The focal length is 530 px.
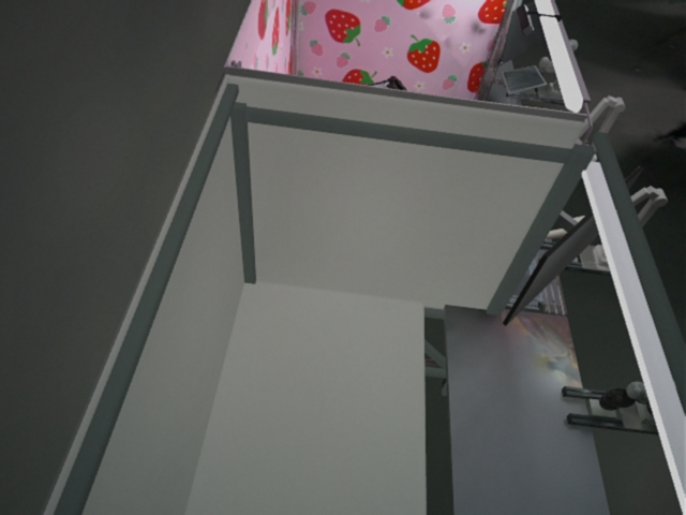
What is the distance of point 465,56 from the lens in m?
2.706

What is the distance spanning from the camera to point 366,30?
264.7 centimetres

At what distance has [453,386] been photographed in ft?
6.466

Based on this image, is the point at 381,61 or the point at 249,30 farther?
the point at 381,61

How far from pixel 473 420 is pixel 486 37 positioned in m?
1.824

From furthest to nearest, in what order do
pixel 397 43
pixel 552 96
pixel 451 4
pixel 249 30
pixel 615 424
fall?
pixel 552 96 > pixel 397 43 > pixel 451 4 > pixel 615 424 > pixel 249 30

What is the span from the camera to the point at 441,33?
263.0 centimetres

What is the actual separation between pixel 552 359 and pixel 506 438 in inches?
15.87

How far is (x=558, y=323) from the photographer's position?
2197mm

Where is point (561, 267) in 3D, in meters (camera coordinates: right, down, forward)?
(0.688, 0.032, 1.684)

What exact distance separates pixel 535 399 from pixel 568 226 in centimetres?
66.5

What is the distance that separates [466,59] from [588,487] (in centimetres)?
201.5

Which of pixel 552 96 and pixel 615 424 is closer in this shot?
pixel 615 424

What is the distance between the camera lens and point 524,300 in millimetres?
1558

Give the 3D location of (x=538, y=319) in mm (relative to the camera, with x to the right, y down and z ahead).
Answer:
(806, 254, 2201)

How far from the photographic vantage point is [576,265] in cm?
237.5

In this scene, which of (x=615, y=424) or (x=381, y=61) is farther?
(x=381, y=61)

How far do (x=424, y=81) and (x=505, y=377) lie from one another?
1618 mm

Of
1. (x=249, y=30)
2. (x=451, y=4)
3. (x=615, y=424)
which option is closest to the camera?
(x=249, y=30)

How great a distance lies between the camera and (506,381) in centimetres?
200.5

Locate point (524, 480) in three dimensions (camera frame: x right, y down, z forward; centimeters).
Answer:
(60.5, 74.1, 177.8)

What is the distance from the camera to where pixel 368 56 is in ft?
9.024

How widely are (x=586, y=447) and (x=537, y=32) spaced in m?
1.929
